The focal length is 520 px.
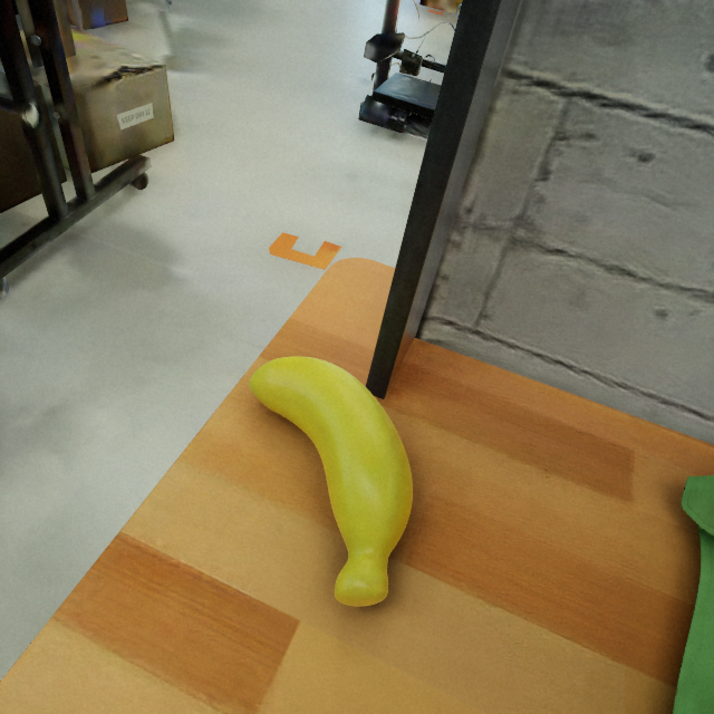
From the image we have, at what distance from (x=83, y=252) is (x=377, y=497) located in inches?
47.15

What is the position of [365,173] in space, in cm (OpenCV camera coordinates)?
(2.5, -55.8, 159.1)

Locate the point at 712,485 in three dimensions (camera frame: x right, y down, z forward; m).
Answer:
(0.131, 0.048, 0.193)

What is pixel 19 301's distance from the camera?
3.360 feet

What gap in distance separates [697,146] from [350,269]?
0.163m

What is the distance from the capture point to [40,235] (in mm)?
1065

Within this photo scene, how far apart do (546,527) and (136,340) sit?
944 mm

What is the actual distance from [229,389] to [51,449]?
11.37 inches

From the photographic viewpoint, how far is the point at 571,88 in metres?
0.168

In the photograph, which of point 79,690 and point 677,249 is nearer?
point 79,690

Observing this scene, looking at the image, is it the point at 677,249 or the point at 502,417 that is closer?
the point at 677,249

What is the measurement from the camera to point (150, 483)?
0.797 meters

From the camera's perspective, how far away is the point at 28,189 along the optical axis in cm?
124.7

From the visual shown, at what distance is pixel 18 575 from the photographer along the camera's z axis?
0.683m

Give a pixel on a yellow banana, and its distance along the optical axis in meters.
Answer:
(340, 413), 0.175 meters

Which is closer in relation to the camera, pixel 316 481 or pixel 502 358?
pixel 316 481

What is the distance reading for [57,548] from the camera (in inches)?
28.07

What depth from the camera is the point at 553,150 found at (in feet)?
0.597
